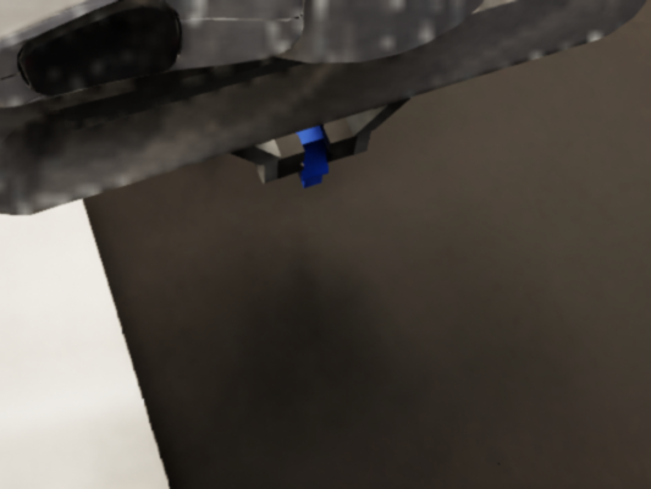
The spot at (469, 256) sits 36 centimetres from the camera.
The camera depth at the spot at (563, 229) is 37 centimetres.
The camera is separated from the spot at (296, 94) by 25 centimetres.
Looking through the camera, the spot at (125, 341) is about 34 centimetres away.
The z-distance from the camera to the spot at (294, 428) is 33 centimetres.
